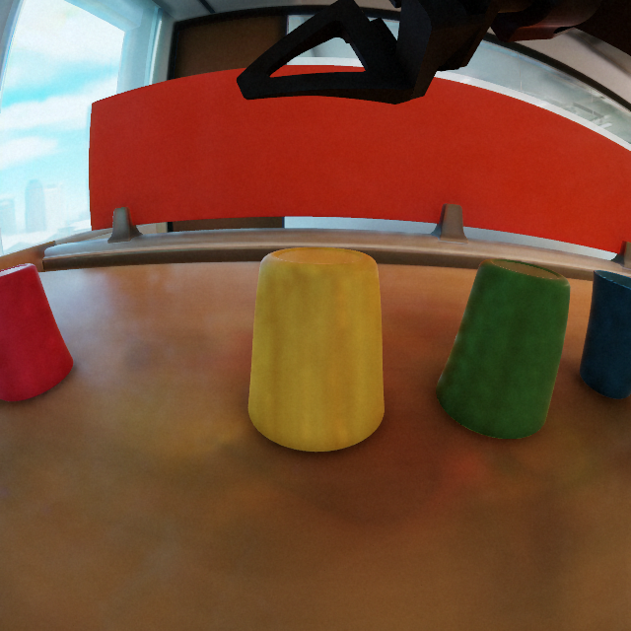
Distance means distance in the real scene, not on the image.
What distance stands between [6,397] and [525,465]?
319 millimetres

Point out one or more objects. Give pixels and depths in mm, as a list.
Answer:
- green plastic cup (497, 346): 131 mm
- yellow plastic cup (318, 409): 130 mm

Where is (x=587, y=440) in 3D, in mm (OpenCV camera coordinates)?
(158, 73, 121)

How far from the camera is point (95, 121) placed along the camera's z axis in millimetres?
464

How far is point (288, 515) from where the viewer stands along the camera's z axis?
0.337 ft

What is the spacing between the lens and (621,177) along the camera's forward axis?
1.566 feet

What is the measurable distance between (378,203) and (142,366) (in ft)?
1.603

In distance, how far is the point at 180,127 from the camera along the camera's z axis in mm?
487

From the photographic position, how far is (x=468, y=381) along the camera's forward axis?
146mm

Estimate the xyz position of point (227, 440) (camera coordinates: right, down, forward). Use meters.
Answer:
(-0.044, 0.062, 0.141)

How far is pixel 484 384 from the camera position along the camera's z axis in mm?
138

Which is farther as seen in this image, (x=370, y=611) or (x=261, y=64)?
(x=261, y=64)

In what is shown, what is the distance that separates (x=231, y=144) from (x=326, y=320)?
52.6cm

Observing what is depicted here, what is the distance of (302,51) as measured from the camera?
115 mm

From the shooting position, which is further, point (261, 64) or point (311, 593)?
point (261, 64)

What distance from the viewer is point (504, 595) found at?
60 millimetres

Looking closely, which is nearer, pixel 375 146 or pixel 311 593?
pixel 311 593

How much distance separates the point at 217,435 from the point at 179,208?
533 mm
